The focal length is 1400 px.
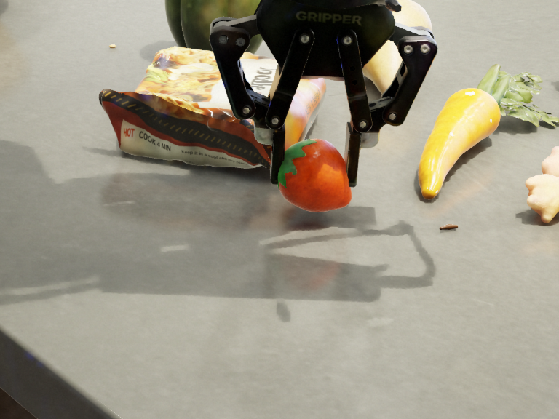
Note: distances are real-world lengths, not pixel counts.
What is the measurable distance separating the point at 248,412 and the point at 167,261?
16.4 centimetres

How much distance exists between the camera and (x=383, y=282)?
0.813 m

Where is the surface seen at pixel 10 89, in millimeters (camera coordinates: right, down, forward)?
(-204, -92, 1066)

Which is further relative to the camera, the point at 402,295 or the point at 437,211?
the point at 437,211

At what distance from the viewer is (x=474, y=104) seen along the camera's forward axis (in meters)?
0.991

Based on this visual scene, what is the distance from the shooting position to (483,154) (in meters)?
1.001

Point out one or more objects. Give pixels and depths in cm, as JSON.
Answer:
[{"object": "orange carrot", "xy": [464, 121], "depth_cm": 97.4}, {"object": "red strawberry", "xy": [322, 179], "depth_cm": 85.8}]

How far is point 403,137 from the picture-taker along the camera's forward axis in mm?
1023

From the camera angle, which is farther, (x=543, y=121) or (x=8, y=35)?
(x=8, y=35)

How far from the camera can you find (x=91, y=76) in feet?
3.612

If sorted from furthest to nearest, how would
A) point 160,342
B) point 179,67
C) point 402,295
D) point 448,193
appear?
point 179,67, point 448,193, point 402,295, point 160,342

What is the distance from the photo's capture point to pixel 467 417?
27.11 inches

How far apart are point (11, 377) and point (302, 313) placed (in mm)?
161

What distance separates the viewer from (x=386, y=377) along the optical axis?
71.8cm

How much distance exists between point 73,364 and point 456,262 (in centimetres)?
25.3

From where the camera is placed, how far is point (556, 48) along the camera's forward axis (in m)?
1.237

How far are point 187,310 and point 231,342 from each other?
1.59 inches

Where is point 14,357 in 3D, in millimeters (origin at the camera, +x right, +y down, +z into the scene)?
(-139, 78, 737)
